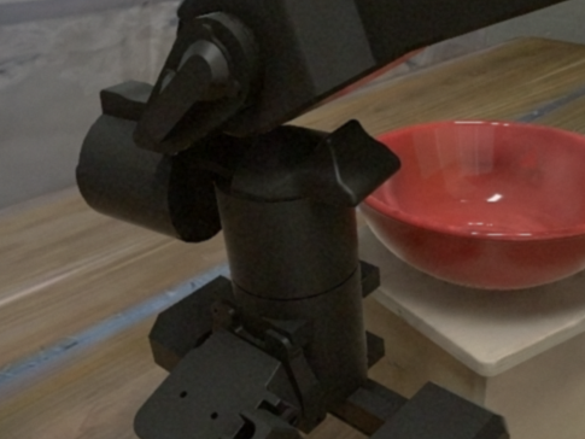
[request] please estimate depth for the spot at pixel (182, 437)
Measure in centimeters. Return JSON.
[reply] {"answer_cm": 30.8}
[request] The red round dish near (455, 193) and the spot at pixel (193, 117): distance in centimeters? Return JSON.
[reply] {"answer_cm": 25.2}
[request] I need to know which of the red round dish near (455, 193) and the spot at pixel (163, 296) is farther from the camera. Return JSON.
[reply] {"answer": "spot at pixel (163, 296)"}
[request] Distance from the spot at pixel (253, 269) to the spot at pixel (509, 269) in centimeters? Return JSON.
[reply] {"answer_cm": 13.2}
